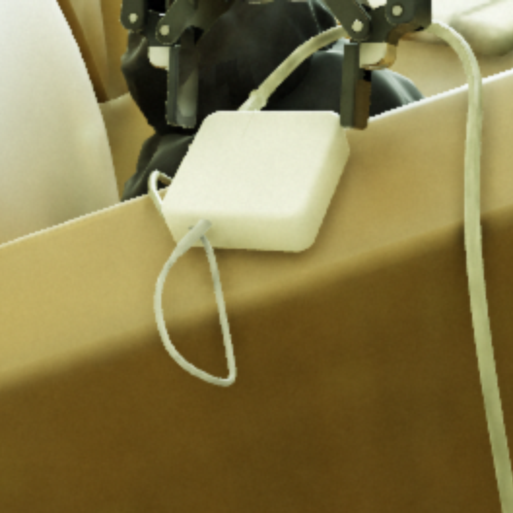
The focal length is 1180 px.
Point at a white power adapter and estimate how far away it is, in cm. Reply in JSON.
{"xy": [257, 173], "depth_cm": 55.6}
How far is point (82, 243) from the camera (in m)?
0.60
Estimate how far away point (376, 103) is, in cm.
76.4
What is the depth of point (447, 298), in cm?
55.9
